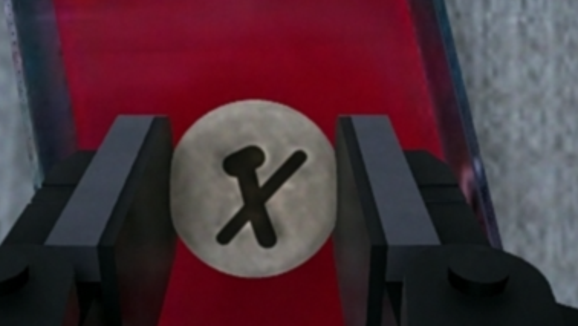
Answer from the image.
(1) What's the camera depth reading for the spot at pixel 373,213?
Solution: about 2.9 inches
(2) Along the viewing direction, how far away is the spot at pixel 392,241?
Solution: about 2.7 inches
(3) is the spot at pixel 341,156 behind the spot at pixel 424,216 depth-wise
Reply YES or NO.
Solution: YES
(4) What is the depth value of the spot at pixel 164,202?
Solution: about 3.8 inches
